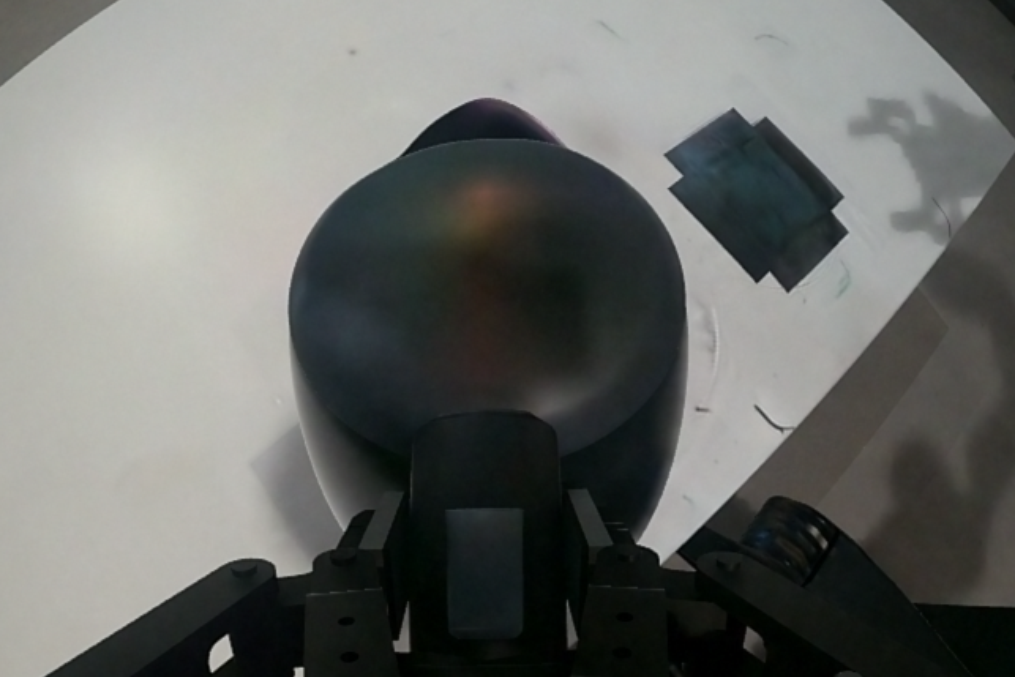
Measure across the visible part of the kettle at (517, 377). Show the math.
True span: about 11.4 cm
Edges: (292, 386), (687, 371)
Span in pixels = sqrt((687 - 292)^2 + (386 - 371)^2) = 395 px
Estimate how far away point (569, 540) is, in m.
0.14
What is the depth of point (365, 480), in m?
0.17
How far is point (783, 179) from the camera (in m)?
0.48
